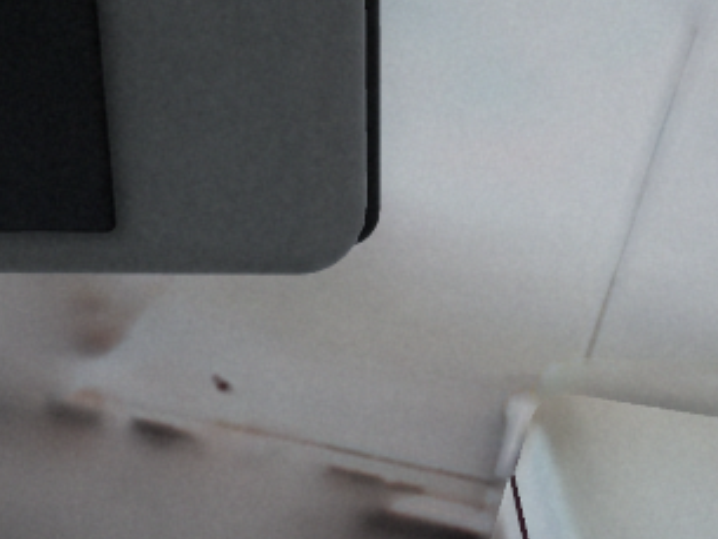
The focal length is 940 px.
Measured from the camera, the closer of point (351, 76) and point (544, 469) is point (351, 76).
Measured in 3D, the distance from point (314, 92) to point (210, 90) is 2.2 inches.
The direct distance between point (3, 267) and point (286, 191) works out to 6.9 inches.
In this image, the depth of point (81, 81) is roughly 19.6 inches.
The estimated distance from point (81, 81) to point (544, 469) is 15.6 inches.
